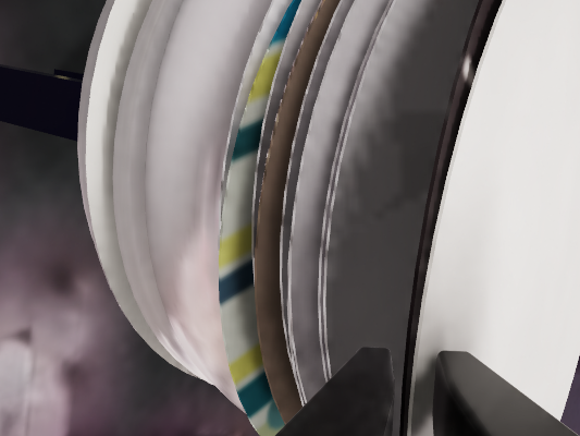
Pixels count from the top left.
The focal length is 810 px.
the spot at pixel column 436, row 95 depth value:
14.6 cm
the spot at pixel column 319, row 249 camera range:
13.7 cm
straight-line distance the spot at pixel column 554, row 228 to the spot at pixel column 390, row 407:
8.5 cm
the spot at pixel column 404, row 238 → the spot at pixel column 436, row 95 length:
2.6 cm
